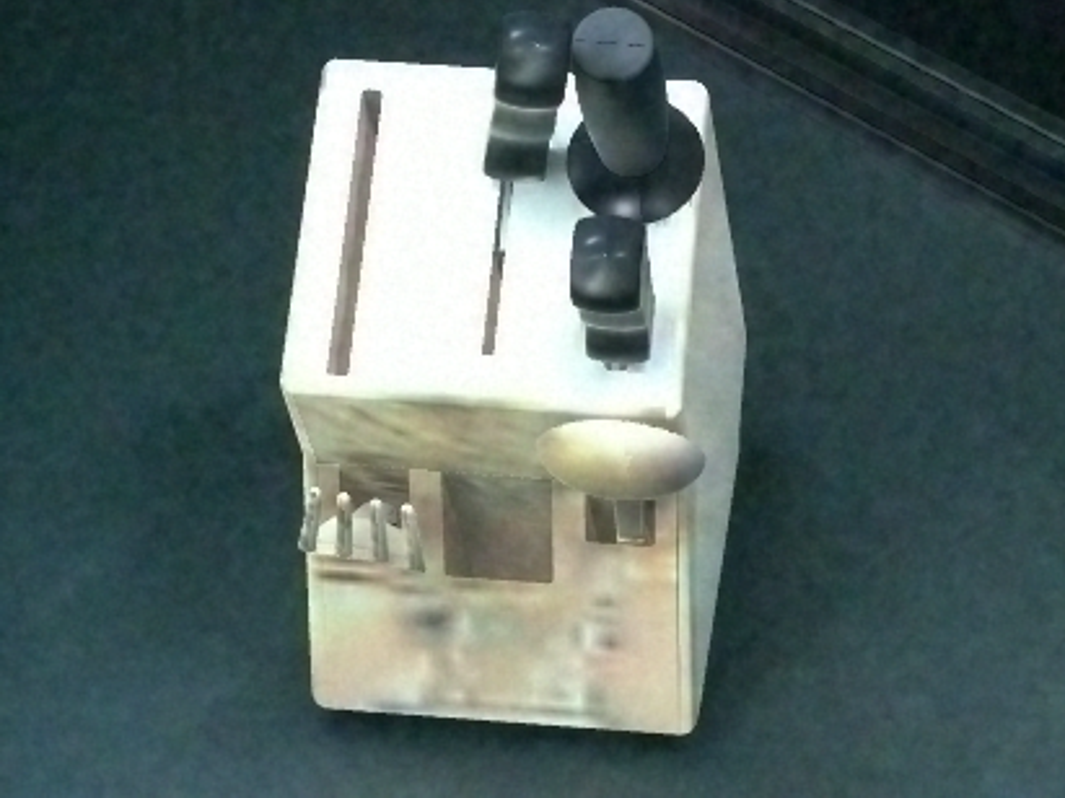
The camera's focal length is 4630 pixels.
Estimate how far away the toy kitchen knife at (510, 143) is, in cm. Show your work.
Actual size ≈ 1.2 cm
Edges: (485, 140), (549, 149)
Apparent size = √((549 − 485)² + (149 − 140)²) = 65 px
Distance from the camera = focal length × actual size / apparent size = 4630 × 1.2 / 65 = 85.5 cm
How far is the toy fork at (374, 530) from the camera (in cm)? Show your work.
Actual size ≈ 2.1 cm
Edges: (304, 518), (419, 539)
Apparent size = √((419 − 304)² + (539 − 518)²) = 117 px
Distance from the camera = focal length × actual size / apparent size = 4630 × 2.1 / 117 = 83.1 cm
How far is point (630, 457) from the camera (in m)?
0.833
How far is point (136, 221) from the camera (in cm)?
105.3
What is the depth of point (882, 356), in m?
1.013
